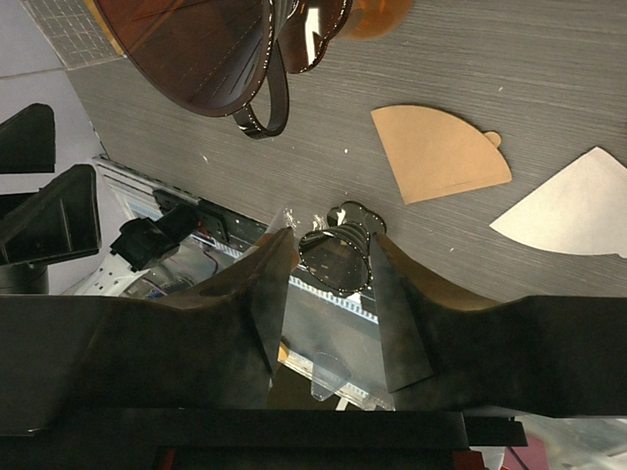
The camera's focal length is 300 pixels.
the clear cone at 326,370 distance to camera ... 73.5 centimetres
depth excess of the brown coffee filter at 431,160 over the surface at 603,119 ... 9.1 centimetres
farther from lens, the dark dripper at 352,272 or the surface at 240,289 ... The dark dripper at 352,272
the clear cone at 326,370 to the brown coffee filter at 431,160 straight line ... 60.1 centimetres
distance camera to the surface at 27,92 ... 62.3 centimetres
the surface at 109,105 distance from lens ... 58.1 centimetres
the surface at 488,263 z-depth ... 35.7 centimetres
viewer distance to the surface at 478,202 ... 31.8 centimetres
